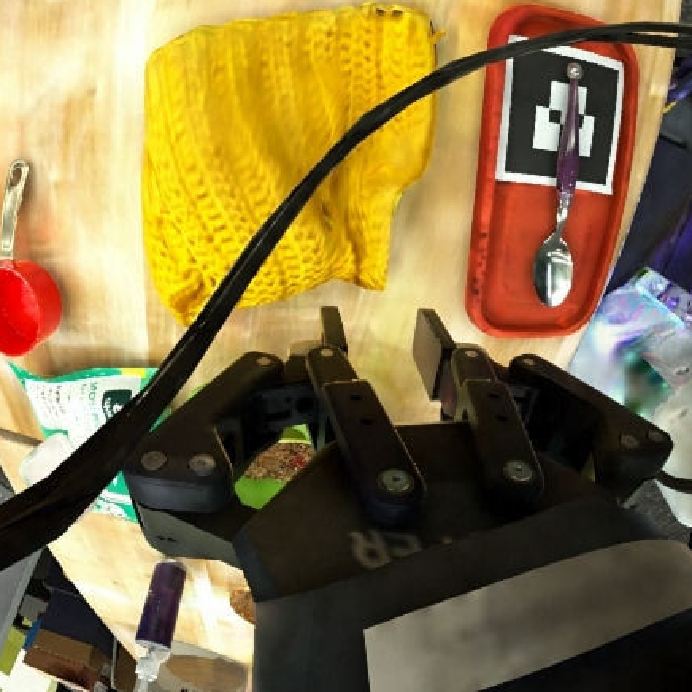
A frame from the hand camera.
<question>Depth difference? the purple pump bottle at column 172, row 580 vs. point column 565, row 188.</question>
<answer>0.248 m</answer>
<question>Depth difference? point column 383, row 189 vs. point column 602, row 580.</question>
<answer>0.184 m</answer>
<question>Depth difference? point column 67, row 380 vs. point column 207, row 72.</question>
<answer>0.130 m</answer>
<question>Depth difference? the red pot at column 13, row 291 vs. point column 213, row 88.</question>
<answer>0.101 m</answer>
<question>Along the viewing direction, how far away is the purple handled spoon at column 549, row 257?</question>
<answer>0.284 m</answer>
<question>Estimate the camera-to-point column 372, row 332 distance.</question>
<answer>0.321 m</answer>
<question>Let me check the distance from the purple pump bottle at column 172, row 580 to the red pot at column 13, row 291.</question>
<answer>0.425 m</answer>
